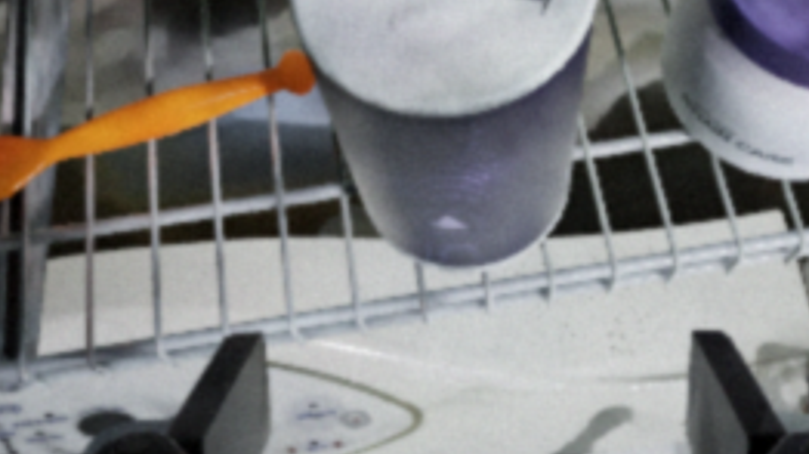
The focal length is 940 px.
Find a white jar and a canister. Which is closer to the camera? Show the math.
White jar: at (727, 125), depth ≈ 35.5 cm
Canister: at (399, 26), depth ≈ 25.0 cm
Comparison: 25.0 < 35.5
Answer: canister
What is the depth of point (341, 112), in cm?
26.6
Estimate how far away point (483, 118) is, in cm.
24.5
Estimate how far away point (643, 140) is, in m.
0.388
